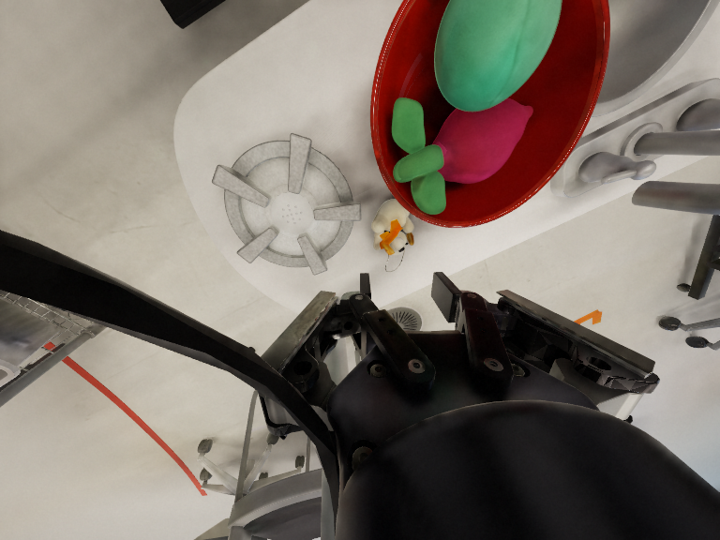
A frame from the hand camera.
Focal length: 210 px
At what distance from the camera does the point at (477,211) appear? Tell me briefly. 7 inches from the camera.
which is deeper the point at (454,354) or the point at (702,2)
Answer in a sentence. My answer is the point at (702,2).
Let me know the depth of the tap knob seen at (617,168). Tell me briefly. Maybe 8 inches.
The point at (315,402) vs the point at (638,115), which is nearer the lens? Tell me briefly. Looks like the point at (315,402).
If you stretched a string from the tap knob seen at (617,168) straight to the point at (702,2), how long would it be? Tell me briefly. Just about 6 inches.
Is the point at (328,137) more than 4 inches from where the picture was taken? Yes.
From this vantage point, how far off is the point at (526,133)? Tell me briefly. About 7 inches.
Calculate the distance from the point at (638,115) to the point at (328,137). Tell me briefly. 12 inches or so.
